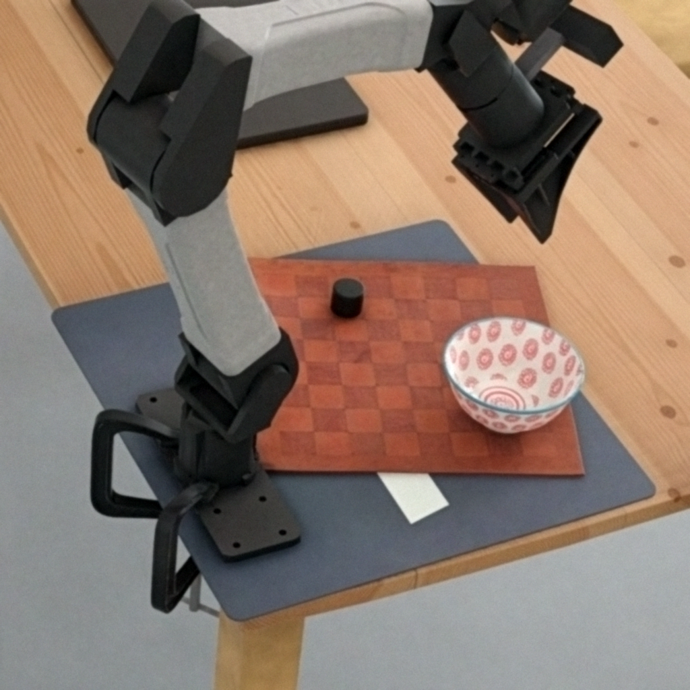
<question>Which is the far one, pixel (334,165) or pixel (573,120)?</question>
<answer>Pixel (334,165).</answer>
<question>Which is the far one, the white bowl near (509,364) or pixel (674,128)?</question>
<answer>Pixel (674,128).</answer>
<question>Which is the far one, pixel (20,251) or pixel (508,101)?</question>
<answer>Pixel (20,251).</answer>
<question>For this image, determine the depth of the black cylinder near (349,289).</question>
<answer>Approx. 196 cm.</answer>
<question>What's the range from the camera to pixel (682,379)?</question>
<answer>Approx. 196 cm.</answer>
<question>Where along the depth axis is pixel (188,390), counting from the camera?</question>
<answer>Approx. 177 cm.</answer>
<question>Kindly provide the distance between the white bowl near (509,364) and the black cylinder near (349,289).</question>
<answer>Approx. 16 cm.</answer>
